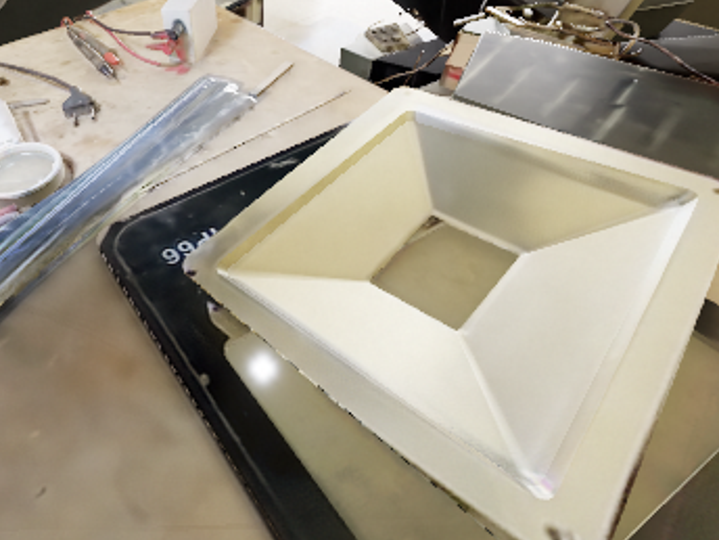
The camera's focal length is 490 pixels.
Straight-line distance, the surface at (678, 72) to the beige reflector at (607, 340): 718 mm.
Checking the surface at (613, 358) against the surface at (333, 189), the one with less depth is the surface at (613, 358).
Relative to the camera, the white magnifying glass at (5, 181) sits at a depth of 322 mm.
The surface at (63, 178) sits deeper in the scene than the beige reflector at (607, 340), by 54 mm.
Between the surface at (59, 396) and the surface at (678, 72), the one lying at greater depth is the surface at (678, 72).
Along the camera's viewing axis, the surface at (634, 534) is 265 mm out.
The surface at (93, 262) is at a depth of 305 mm.
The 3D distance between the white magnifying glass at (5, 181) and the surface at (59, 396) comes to 202 mm.
